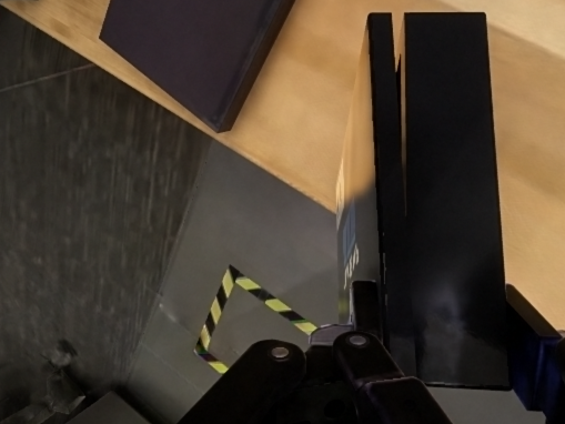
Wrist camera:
Which is closest to the camera between the dark purple flat box seen at <201, 17> and point <244, 226>? Tell me briefly.
Answer:
The dark purple flat box seen at <201, 17> is nearer the lens.
Which is more close to camera, point <503, 37> or point <333, 224>? Tell me briefly.
Answer:
Point <503, 37> is closest.
Is point <544, 36> further back in the scene than point <347, 107>? Write 1 for yes and 0 for no.
Answer:
0
Please tell me the depth of point <414, 38> as seen from the camera. I need it in millimetres. Tell me briefly.
Answer:
172 millimeters, roughly.
Find the depth of point <462, 226>. I need it in millimetres. Tell me briefly.
Answer:
About 149 millimeters.
If I drew a straight line from point <503, 37> to the dark purple flat box seen at <201, 17>, how long would it be, in millimetres? Tell me briefly.
Answer:
Roughly 226 millimeters in a straight line.
